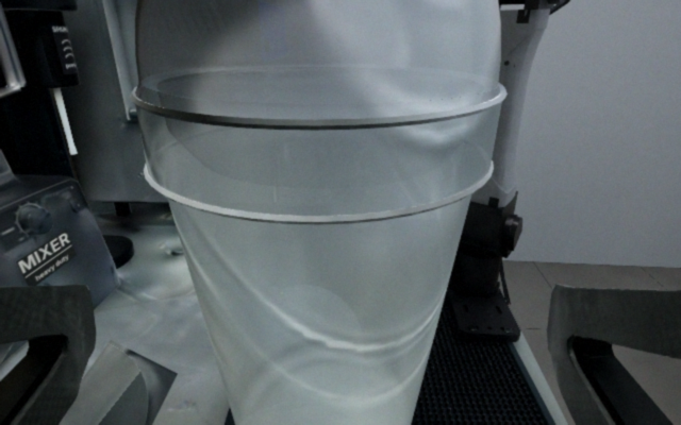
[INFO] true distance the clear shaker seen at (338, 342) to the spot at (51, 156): 64.1 centimetres
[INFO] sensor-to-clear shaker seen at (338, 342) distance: 9.5 centimetres
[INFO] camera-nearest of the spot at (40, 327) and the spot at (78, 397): the spot at (40, 327)
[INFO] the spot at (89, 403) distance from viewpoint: 20.5 centimetres
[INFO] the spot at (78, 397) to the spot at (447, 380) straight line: 32.4 centimetres
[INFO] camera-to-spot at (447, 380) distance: 40.4 centimetres
